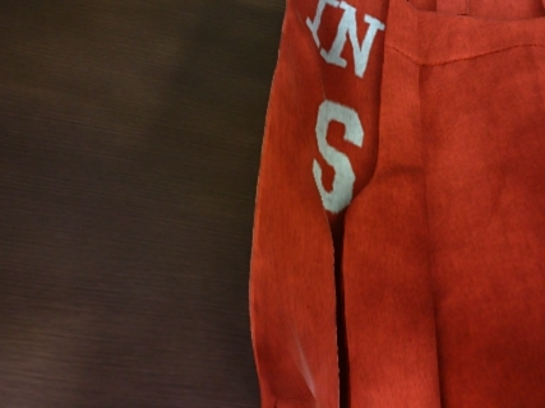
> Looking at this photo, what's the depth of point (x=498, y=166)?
Roughly 204 millimeters from the viewpoint.
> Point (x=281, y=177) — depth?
Maybe 149 millimeters.
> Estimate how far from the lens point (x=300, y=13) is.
That's 201 millimeters.
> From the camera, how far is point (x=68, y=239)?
It's roughly 204 millimeters from the lens.
